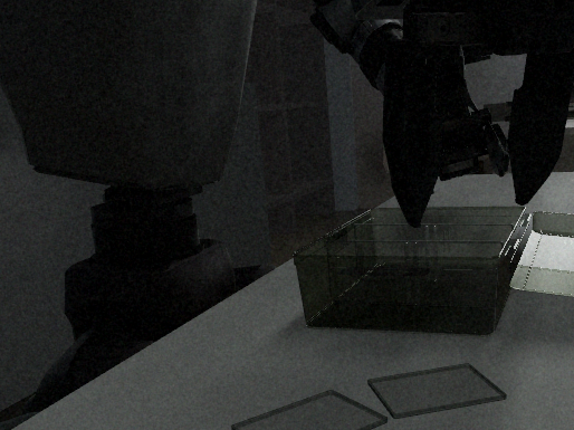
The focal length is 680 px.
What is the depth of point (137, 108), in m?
0.473
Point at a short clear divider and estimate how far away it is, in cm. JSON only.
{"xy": [456, 393], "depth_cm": 29.4}
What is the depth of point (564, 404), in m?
0.281
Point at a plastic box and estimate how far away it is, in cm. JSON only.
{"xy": [555, 256], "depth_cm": 42.5}
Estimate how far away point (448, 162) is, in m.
0.619
